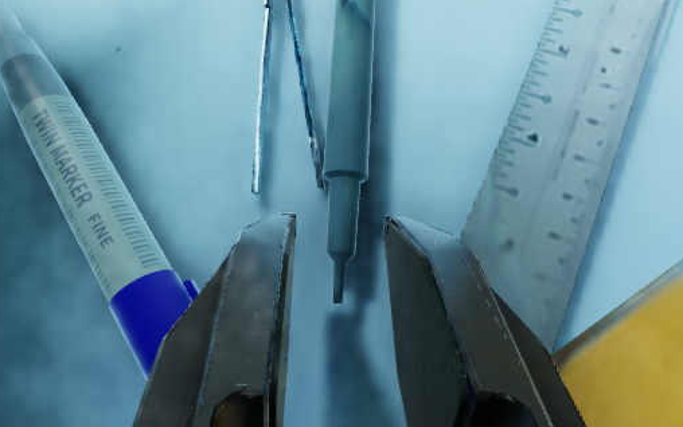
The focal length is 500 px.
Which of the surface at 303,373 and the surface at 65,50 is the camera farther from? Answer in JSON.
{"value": "surface at 65,50"}

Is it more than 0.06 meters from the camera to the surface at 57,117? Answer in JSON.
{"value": true}

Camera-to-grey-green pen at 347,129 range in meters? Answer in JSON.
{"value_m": 0.112}

